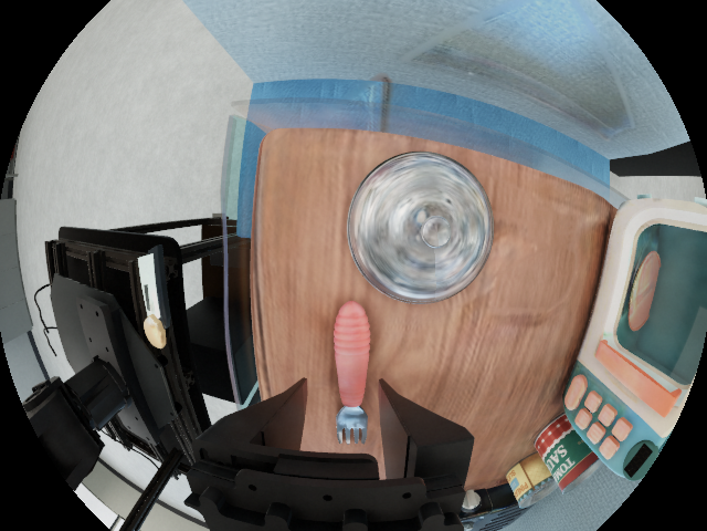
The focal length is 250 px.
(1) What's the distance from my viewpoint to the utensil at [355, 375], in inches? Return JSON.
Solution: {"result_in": 5.8}
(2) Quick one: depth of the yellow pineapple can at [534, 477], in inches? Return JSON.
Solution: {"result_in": 6.4}
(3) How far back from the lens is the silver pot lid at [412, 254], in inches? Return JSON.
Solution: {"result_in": 5.2}
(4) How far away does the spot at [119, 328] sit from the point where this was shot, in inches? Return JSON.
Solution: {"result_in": 6.6}
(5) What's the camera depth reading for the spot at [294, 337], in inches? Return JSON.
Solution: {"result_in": 6.3}
